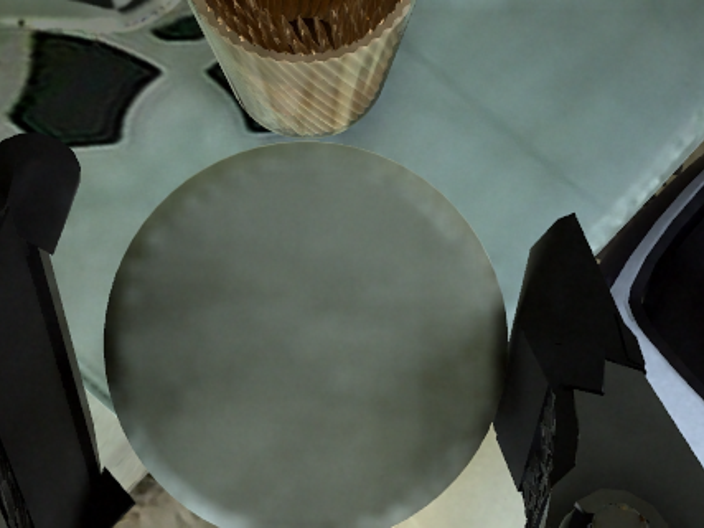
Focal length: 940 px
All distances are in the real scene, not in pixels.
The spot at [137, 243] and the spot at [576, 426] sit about 6cm from each other.
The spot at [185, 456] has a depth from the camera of 11cm.
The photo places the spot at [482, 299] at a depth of 11cm.
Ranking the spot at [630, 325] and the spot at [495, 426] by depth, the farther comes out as the spot at [630, 325].
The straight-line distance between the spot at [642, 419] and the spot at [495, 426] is 3cm.
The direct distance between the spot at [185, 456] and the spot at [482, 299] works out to 4cm.
